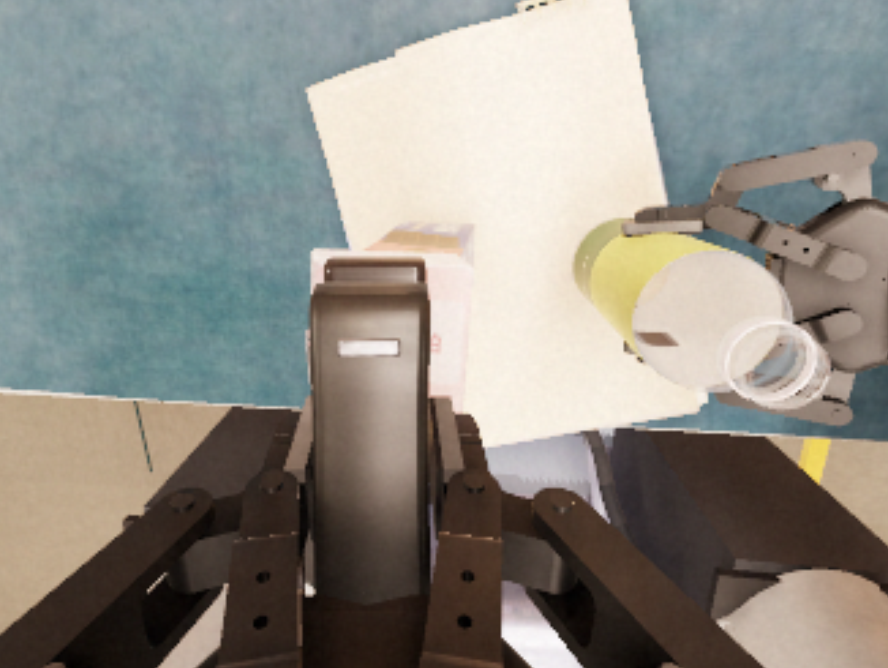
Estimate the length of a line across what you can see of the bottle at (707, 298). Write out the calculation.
True size ≈ 6.0 cm
Opposite edges: (678, 384), (724, 248)
Size in the image = √((724 - 678)² + (384 - 248)²) = 144 px
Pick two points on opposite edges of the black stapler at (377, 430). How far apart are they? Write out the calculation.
True size ≈ 2.6 cm
Opposite edges: (313, 431), (429, 430)
Size in the image = √((429 - 313)² + (431 - 430)²) = 116 px
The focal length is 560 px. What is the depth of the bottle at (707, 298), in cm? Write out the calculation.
Depth = focal length · true size / size in the image = 560 · 6.0 / 144 = 23.3 cm
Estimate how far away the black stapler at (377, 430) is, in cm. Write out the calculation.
Depth = focal length · true size / size in the image = 560 · 2.6 / 116 = 12.6 cm
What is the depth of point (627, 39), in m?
0.362
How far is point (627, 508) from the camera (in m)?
0.716
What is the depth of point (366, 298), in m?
0.124
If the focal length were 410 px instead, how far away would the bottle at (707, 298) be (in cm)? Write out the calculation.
Depth = focal length · true size / size in the image = 410 · 6.0 / 144 = 17.1 cm
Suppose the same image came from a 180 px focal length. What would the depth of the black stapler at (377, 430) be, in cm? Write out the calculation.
Depth = focal length · true size / size in the image = 180 · 2.6 / 116 = 4.0 cm
